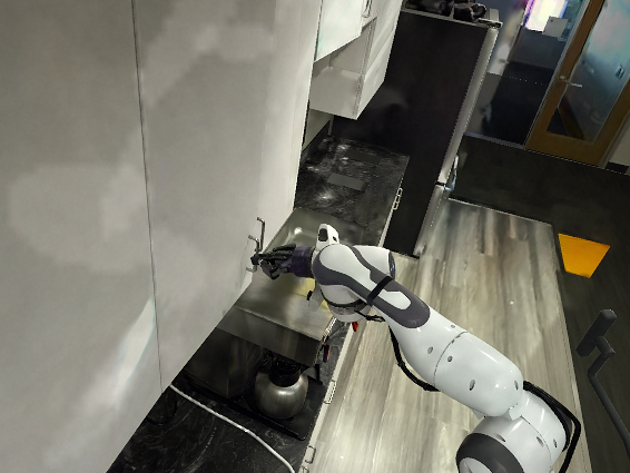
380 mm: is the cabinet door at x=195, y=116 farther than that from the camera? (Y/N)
Y
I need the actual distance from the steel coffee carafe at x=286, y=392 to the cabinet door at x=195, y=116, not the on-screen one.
930 mm
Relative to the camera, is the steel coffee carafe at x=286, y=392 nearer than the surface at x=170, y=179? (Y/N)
N
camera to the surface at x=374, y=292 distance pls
821 mm
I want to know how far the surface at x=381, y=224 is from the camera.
2440 mm
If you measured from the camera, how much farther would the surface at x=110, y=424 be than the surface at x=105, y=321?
108 mm
